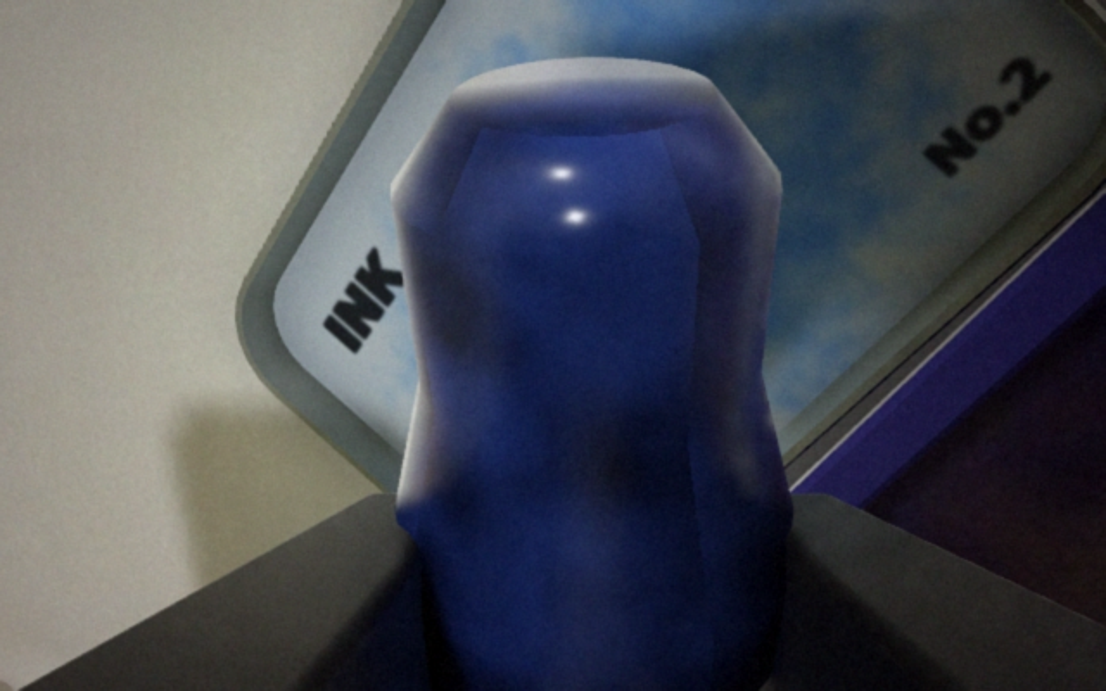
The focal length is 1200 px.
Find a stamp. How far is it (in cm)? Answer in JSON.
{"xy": [593, 557], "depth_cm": 5.4}
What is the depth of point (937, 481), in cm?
13.6
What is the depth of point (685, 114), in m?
0.050
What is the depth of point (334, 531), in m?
0.060
